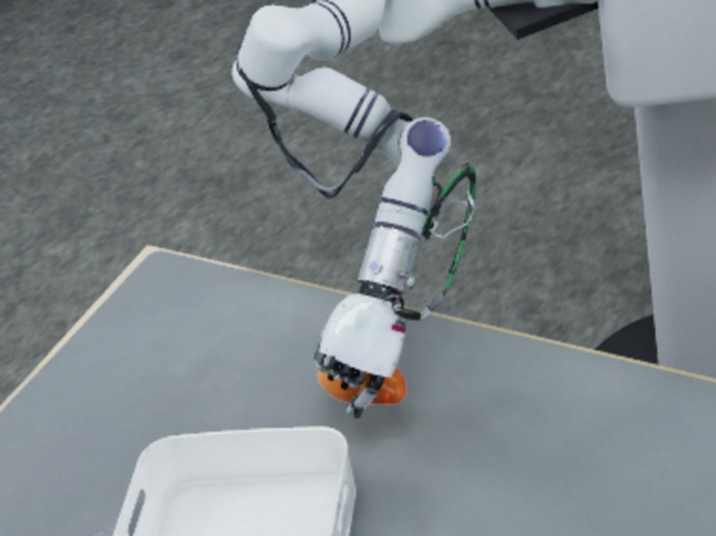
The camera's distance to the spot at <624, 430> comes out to 1.53 m.
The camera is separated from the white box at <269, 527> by 1.53 m.
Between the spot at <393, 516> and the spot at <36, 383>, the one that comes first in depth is the spot at <393, 516>.
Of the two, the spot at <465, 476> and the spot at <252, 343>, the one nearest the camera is the spot at <465, 476>.
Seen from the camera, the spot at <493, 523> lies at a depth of 1.47 m.
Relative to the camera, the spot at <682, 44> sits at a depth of 1.59 m.
